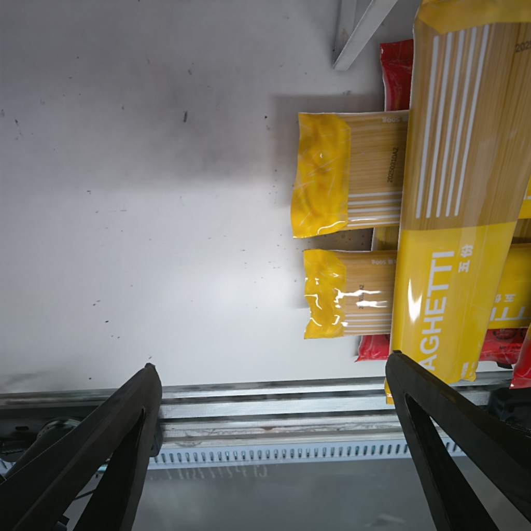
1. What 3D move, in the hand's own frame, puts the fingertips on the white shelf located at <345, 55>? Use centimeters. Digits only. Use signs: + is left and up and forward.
[-5.8, 12.9, 15.6]
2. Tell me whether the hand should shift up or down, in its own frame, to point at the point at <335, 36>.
up
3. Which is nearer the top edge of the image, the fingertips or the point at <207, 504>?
the fingertips
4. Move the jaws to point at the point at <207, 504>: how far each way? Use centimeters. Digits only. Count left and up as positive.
[9.0, -42.1]
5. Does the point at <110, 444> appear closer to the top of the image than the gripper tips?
no
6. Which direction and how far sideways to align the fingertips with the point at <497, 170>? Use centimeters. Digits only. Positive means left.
-14.3
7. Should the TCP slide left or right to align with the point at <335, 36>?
right
